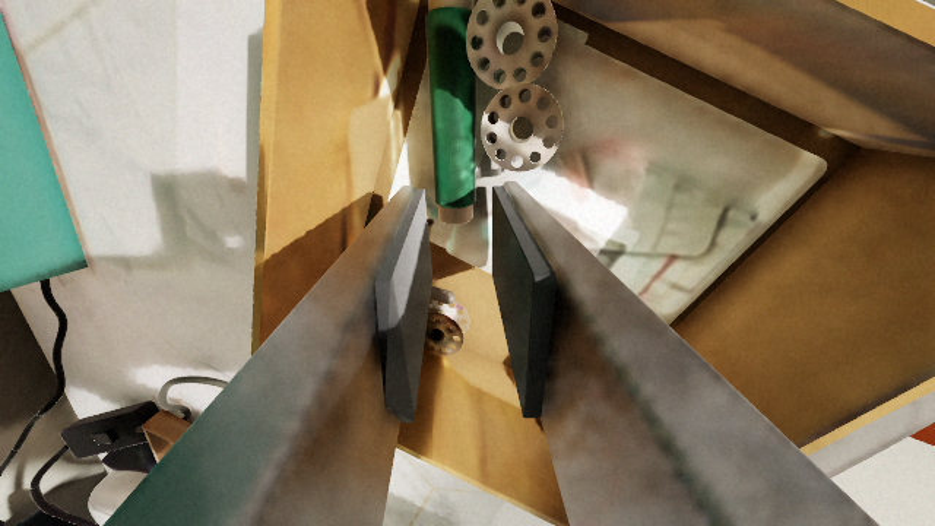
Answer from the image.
**Question:** State the gripper-frame displacement from the fingertips to the black cable seen at (32, 420).
A: right 26.2 cm, down 13.7 cm, forward 4.9 cm
B: right 26.2 cm, up 13.7 cm, forward 4.9 cm
C: left 26.2 cm, up 13.7 cm, forward 4.9 cm
D: left 26.2 cm, down 13.7 cm, forward 4.9 cm
**Answer:** D

**Question:** how far is the dark cord seen at (165, 405) away from the gripper tips
A: 44.9 cm
B: 7.1 cm
C: 24.3 cm
D: 13.1 cm
**Answer:** C

**Question:** Operator check: the spot at (5, 67) left or right of TCP?
A: right
B: left
**Answer:** B

**Question:** How far ahead along the tool axis is the spot at (403, 3) from the TCP, in centimeters?
**Answer:** 1.1 cm.

